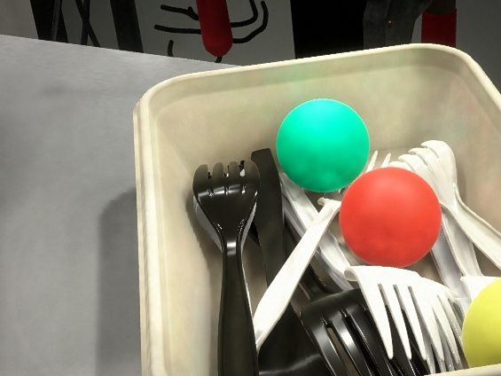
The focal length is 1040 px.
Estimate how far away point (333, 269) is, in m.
0.388
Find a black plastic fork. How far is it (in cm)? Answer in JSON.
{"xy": [226, 197], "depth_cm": 41.4}
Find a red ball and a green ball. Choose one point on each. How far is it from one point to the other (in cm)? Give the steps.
Red ball: at (384, 212), depth ~ 38.6 cm
Green ball: at (314, 137), depth ~ 42.7 cm
Gap across the image ~ 3.8 cm
Depth gap = 42.7 - 38.6 = 4.1 cm
Straight-line distance = sqrt(gap across the image**2 + depth gap**2) = sqrt(3.8**2 + 4.1**2) = 5.6 cm
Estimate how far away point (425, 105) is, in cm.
47.3
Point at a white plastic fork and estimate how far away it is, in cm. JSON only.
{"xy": [419, 294], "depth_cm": 35.1}
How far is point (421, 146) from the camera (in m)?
0.475
